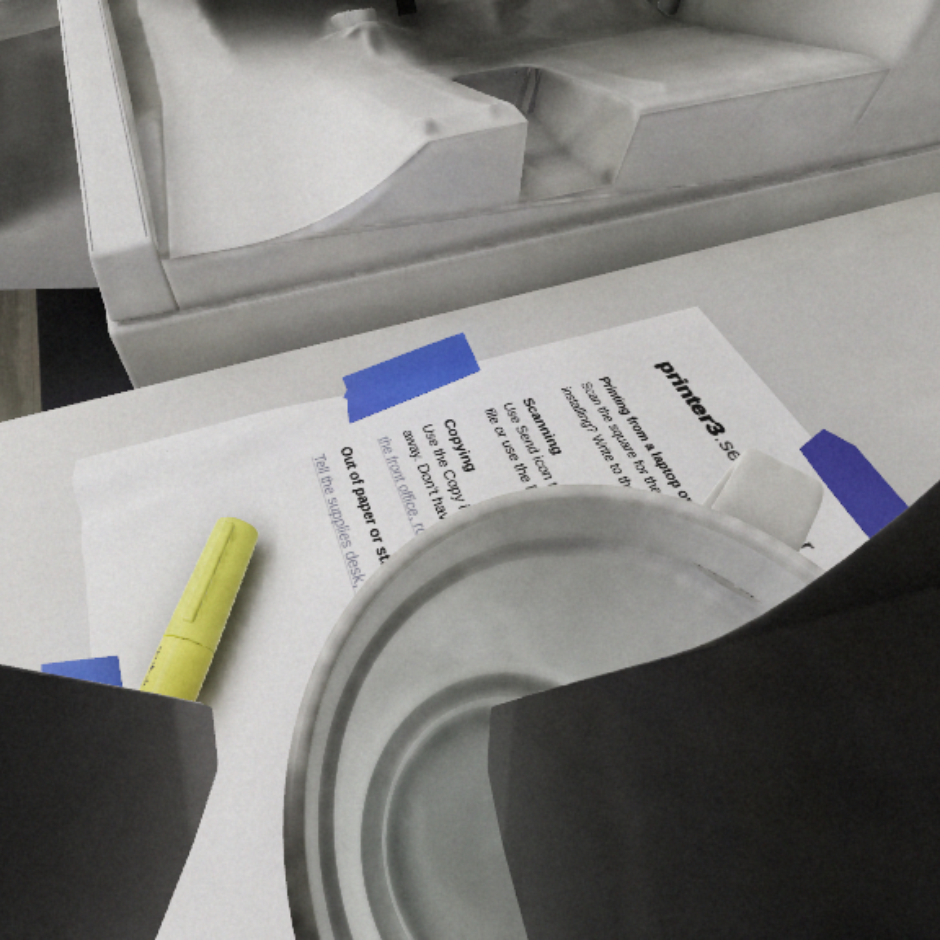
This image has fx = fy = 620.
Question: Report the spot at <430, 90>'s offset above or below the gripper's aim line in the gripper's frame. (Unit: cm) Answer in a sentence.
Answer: It's 14.5 cm up in the gripper's frame.

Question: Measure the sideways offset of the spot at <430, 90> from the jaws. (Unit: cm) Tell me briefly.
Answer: Approximately 2.6 cm to the right.

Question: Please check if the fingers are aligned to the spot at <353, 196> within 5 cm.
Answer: no

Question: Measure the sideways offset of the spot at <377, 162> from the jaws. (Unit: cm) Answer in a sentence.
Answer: That's 0.2 cm to the right.

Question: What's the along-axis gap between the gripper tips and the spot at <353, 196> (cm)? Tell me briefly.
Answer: 19.7 cm in the pointing direction.

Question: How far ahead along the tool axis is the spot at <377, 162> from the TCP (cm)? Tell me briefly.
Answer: Roughly 20.3 cm.

